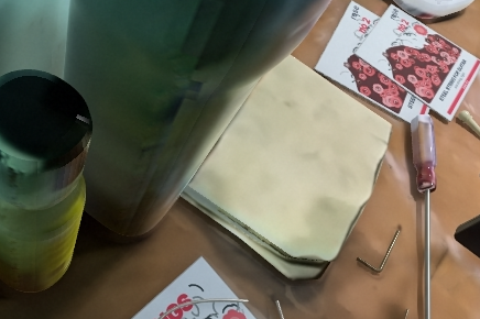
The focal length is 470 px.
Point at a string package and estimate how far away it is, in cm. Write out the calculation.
Location: (413, 42)
Endpoints: (374, 27), (466, 92)
Span in pixels = √((466 − 374)² + (92 − 27)²) = 113 px
Real span ≈ 9.0 cm
Depth = focal length × real span ÷ span in pixels = 470 × 9.0 ÷ 113 = 37.4 cm
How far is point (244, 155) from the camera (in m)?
0.283
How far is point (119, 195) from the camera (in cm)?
20.9
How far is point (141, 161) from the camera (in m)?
0.179
